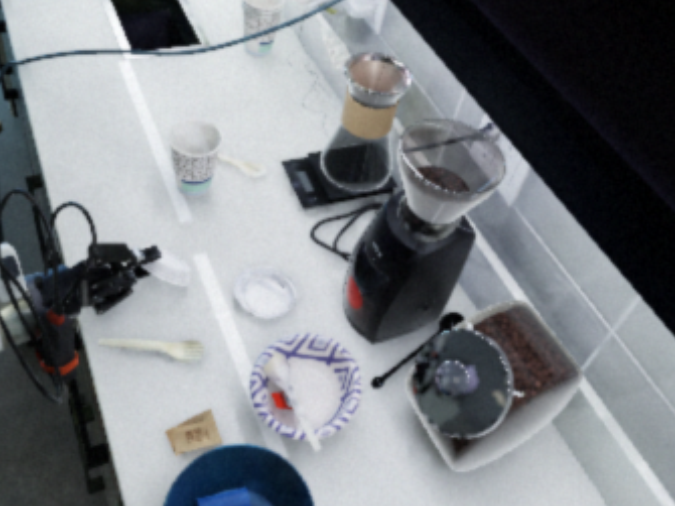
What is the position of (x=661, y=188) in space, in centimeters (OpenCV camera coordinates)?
(18.8, -3.8, 41.2)

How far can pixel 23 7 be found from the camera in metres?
1.466

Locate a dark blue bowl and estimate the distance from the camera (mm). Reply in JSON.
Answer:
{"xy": [289, 496], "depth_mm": 901}

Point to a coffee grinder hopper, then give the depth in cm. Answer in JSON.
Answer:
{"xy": [468, 148], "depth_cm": 88.4}

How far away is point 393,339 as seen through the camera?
1109 mm

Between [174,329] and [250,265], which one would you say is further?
[250,265]

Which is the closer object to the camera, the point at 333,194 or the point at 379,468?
the point at 379,468

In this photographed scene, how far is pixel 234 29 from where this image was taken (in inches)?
60.70

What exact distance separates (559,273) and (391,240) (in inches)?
9.31

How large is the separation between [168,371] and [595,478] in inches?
23.71

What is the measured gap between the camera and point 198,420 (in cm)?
97.5

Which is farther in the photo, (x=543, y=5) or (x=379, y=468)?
(x=379, y=468)

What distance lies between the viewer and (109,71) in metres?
1.383

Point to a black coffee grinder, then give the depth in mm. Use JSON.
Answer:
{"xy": [408, 253], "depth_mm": 955}

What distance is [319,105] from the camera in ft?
4.675

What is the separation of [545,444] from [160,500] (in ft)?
1.734

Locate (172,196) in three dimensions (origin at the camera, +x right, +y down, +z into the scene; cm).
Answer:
(-28.2, -9.8, 121.0)

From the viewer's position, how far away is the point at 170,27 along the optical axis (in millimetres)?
1748

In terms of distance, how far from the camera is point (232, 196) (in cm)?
123.3

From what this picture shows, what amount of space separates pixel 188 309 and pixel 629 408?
0.622 m

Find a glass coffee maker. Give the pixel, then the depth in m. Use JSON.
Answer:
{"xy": [369, 156], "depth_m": 1.206}
